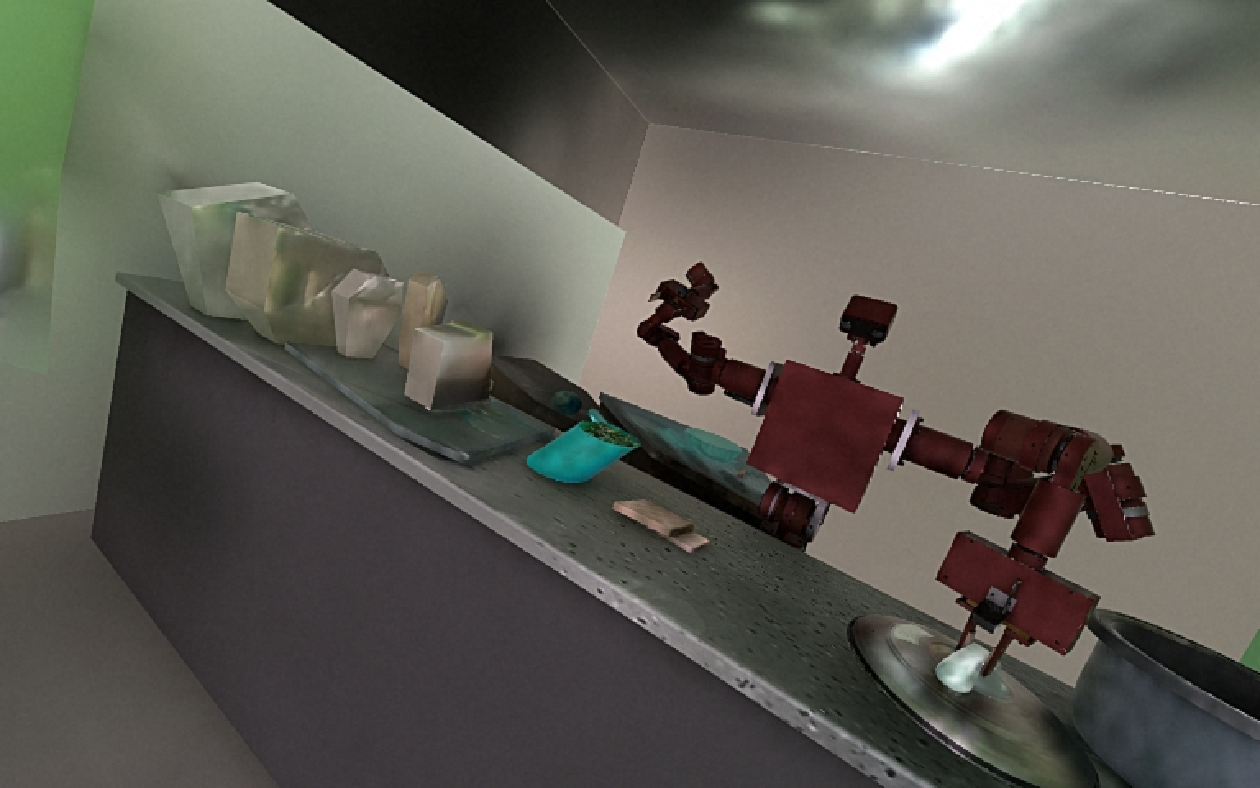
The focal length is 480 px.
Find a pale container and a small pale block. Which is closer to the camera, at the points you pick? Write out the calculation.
Pale container: pixel (448, 350), depth ~ 105.5 cm
Small pale block: pixel (365, 314), depth ~ 129.8 cm
Comparison: 105.5 < 129.8
Closer: pale container
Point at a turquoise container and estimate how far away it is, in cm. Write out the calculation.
Location: (565, 463)
Opposite edges: (568, 430), (597, 473)
Size in the image = sqrt((597 - 568)**2 + (473 - 430)**2) = 52 px
Physical size ~ 10.6 cm
Depth = focal length * physical size / size in the image = 480 * 10.6 / 52 = 97.8 cm
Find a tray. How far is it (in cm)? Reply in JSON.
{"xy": [474, 440], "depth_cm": 101.8}
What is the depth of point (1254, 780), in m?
0.544
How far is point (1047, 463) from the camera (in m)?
0.579
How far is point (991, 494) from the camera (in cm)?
103.4
